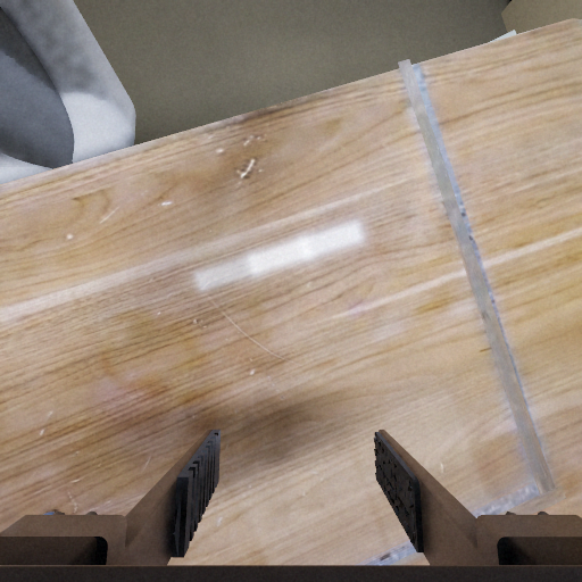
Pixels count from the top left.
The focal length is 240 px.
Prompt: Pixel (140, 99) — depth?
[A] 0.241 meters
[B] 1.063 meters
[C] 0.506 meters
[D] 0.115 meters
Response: B

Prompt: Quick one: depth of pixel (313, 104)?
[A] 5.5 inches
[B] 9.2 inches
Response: B

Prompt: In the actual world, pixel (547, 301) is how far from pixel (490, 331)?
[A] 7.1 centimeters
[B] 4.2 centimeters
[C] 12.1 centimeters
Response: A

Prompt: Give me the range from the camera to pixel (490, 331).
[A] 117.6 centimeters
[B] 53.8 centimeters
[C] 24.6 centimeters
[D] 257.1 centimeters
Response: C

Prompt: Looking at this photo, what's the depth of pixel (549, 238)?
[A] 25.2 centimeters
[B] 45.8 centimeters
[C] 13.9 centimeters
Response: A

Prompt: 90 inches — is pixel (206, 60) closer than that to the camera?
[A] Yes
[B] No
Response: A

